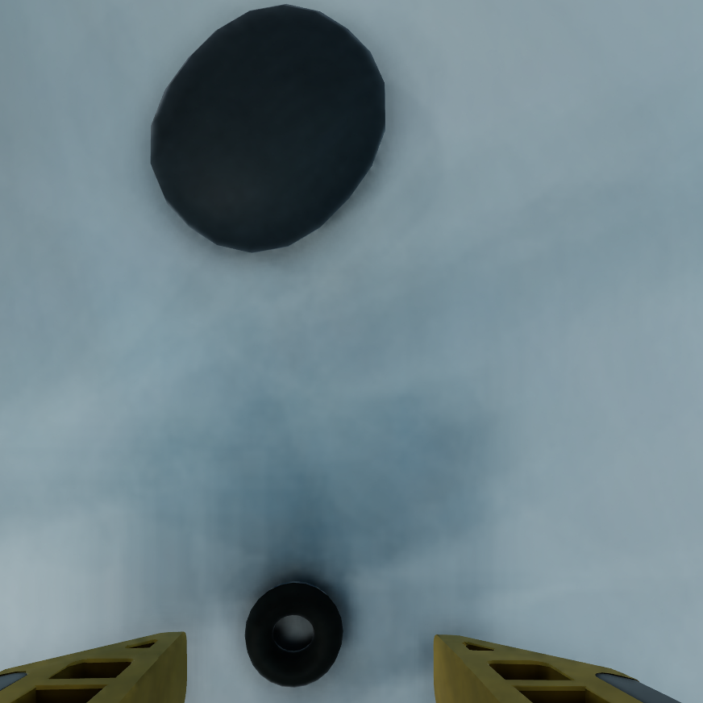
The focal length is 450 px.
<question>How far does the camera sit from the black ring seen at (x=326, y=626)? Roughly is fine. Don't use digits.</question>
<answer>four inches</answer>
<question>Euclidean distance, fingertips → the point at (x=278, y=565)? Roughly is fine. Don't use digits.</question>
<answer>one inch</answer>
